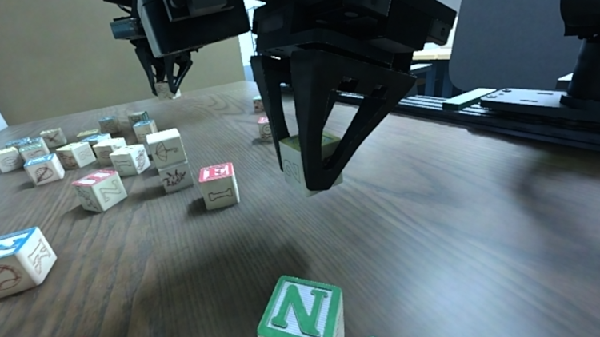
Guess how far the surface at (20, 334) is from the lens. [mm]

About 141 mm.

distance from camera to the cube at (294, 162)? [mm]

About 156 mm.

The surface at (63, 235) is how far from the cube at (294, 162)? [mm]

About 226 mm.

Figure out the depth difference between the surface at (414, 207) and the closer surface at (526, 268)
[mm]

About 57 mm.

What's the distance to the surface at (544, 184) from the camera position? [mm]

About 228 mm.

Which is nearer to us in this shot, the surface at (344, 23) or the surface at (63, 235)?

The surface at (344, 23).

